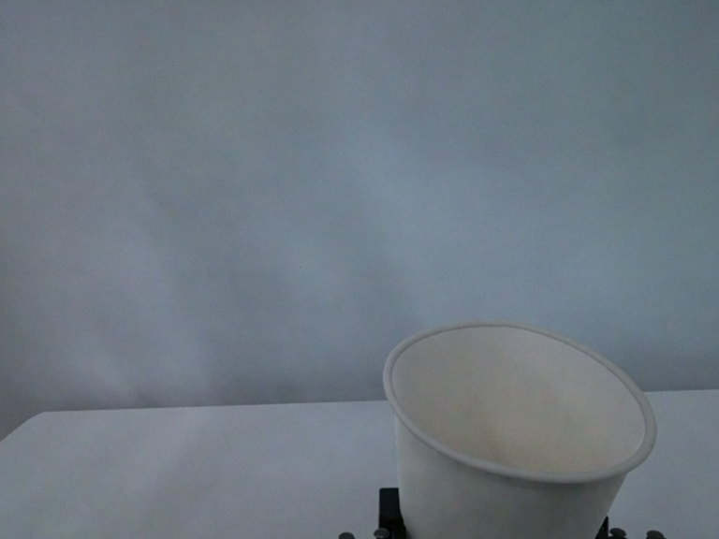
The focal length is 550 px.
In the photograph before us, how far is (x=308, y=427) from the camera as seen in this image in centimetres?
56.0

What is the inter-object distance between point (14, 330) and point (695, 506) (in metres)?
0.862

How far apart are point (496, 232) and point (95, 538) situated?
0.472m

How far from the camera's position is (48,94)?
55.3cm

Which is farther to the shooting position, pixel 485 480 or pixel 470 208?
pixel 470 208

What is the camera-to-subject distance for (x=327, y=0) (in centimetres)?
39.9

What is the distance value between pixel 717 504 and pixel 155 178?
1.737 feet

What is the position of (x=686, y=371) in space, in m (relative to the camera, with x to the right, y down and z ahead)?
(0.257, 0.080, 0.430)

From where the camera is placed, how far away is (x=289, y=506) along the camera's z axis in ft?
1.531

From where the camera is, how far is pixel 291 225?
20.19 inches

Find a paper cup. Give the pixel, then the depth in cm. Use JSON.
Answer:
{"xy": [505, 447], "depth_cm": 19.7}

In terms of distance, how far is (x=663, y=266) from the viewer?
0.398 metres

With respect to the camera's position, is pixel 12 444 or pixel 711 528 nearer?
pixel 711 528

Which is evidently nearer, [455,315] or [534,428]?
[534,428]

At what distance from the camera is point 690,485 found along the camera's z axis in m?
0.348

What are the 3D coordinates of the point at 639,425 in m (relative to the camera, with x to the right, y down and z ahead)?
(0.073, 0.041, 0.143)

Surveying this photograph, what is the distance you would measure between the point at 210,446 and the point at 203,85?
1.224 ft

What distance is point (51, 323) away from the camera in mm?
761
